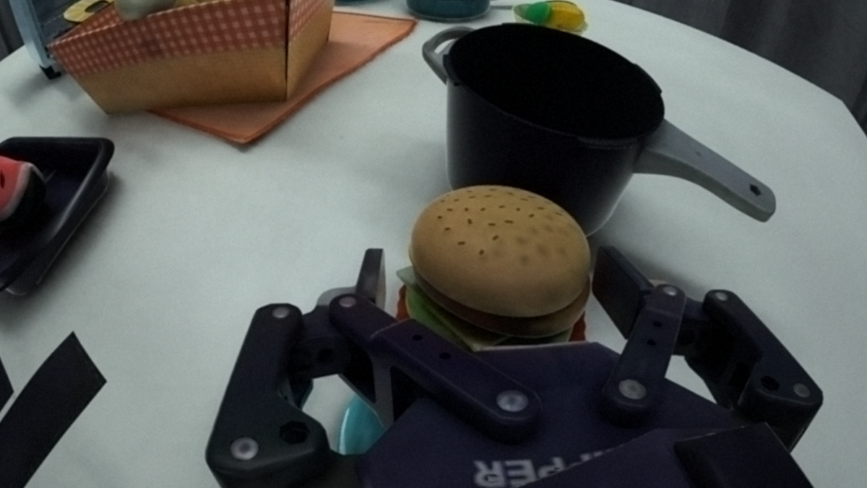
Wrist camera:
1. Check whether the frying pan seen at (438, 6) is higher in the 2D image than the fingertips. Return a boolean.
true
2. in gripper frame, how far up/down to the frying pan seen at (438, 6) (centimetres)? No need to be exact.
up: 16 centimetres
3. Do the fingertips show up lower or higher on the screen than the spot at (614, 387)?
higher
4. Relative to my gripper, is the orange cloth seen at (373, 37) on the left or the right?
left
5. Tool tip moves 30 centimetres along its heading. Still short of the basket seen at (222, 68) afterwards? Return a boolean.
false
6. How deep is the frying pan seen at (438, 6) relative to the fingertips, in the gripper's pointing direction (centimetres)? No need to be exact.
about 35 centimetres
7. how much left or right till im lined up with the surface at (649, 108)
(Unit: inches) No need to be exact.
right: 4 inches
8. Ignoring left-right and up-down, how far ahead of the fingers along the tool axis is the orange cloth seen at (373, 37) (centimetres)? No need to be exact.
about 31 centimetres
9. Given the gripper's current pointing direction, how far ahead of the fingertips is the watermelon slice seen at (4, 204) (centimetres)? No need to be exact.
about 4 centimetres
